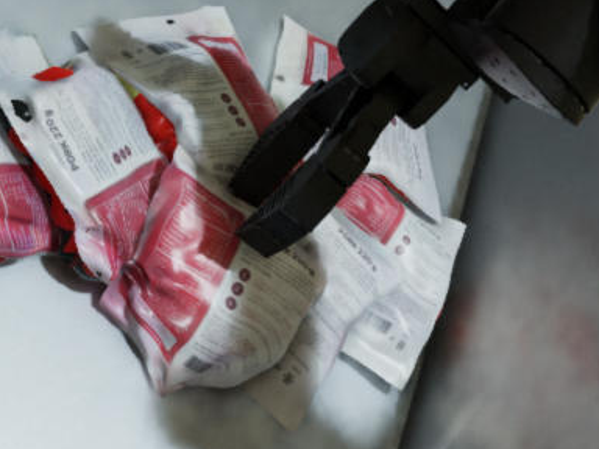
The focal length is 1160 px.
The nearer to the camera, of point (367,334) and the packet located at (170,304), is the packet located at (170,304).
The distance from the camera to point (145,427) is 731 millimeters.
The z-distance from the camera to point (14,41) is 771 millimeters.
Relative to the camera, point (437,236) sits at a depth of 926 millimeters.
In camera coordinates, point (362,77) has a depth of 699 millimeters.
